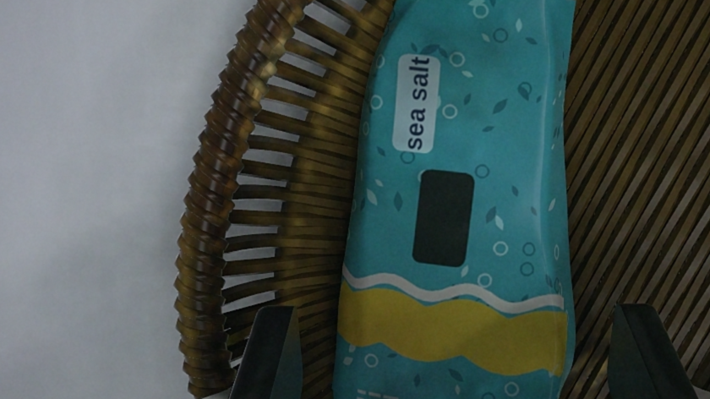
TCP delta to the point at (483, 278) ... right by 0.7cm, up by 0.3cm, forward by 1.2cm
finger-to-point at (483, 308) gap ... 1.2cm
